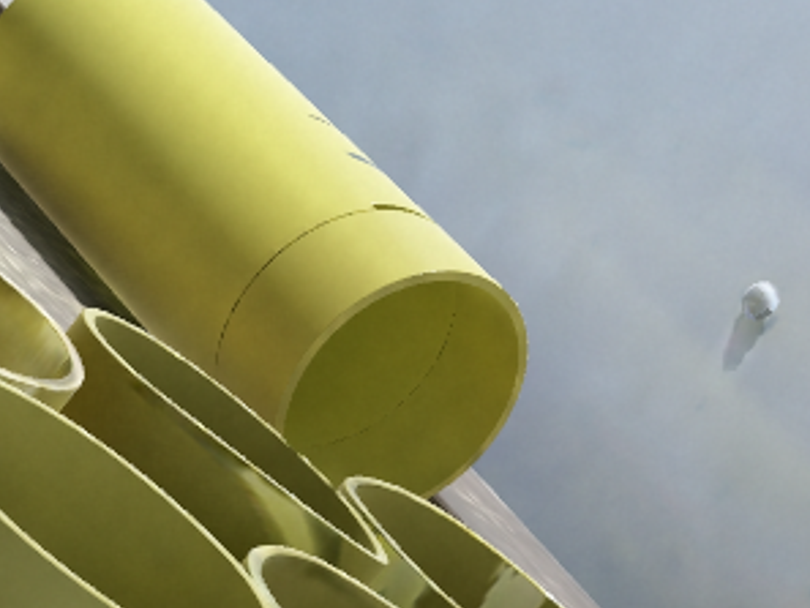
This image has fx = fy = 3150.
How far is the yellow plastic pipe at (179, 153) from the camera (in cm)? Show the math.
True span ≈ 5.0 cm
Endpoints: (80, 253), (269, 64)
Apparent span = √((269 - 80)² + (253 - 64)²) = 267 px
Distance from the camera = focal length · true span / apparent span = 3150 · 5.0 / 267 = 59.0 cm
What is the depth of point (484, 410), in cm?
56.8
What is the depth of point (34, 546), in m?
0.307
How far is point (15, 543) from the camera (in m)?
0.307
